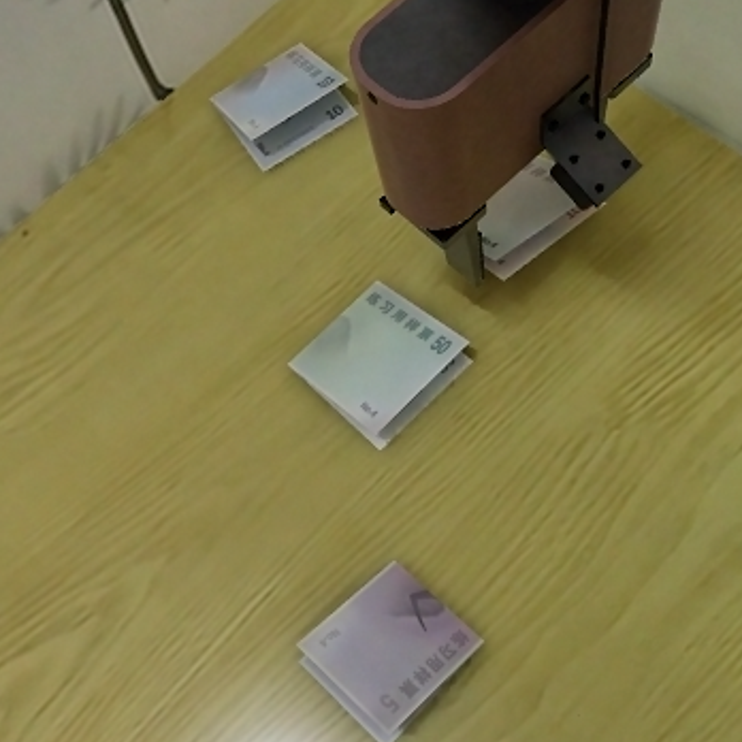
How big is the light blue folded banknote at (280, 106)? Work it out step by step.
True span ≈ 7.1 cm
Edges: (236, 134), (338, 72)
Span in pixels = sqrt((338 - 236)^2 + (134 - 72)^2) = 119 px
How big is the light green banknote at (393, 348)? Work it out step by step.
True span ≈ 7.0 cm
Edges: (334, 408), (428, 314)
Span in pixels = sqrt((428 - 334)^2 + (408 - 314)^2) = 133 px
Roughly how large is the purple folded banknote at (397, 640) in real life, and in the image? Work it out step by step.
True span ≈ 6.7 cm
Edges: (337, 701), (438, 599)
Span in pixels = sqrt((438 - 337)^2 + (701 - 599)^2) = 144 px
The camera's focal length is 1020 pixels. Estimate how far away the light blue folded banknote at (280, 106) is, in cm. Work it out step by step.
Distance = focal length * true span / span in pixels = 1020 * 7.1 / 119 = 60.9 cm
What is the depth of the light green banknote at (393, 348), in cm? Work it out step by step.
Distance = focal length * true span / span in pixels = 1020 * 7.0 / 133 = 53.7 cm
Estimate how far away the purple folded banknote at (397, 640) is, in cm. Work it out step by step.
Distance = focal length * true span / span in pixels = 1020 * 6.7 / 144 = 47.5 cm
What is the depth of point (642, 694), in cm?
46.1
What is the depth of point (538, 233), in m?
0.517
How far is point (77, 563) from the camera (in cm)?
52.3
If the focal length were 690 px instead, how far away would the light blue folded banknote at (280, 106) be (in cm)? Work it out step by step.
Distance = focal length * true span / span in pixels = 690 * 7.1 / 119 = 41.2 cm
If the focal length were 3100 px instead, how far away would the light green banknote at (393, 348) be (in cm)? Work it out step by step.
Distance = focal length * true span / span in pixels = 3100 * 7.0 / 133 = 163.2 cm
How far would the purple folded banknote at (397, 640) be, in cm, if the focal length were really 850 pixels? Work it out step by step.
Distance = focal length * true span / span in pixels = 850 * 6.7 / 144 = 39.5 cm
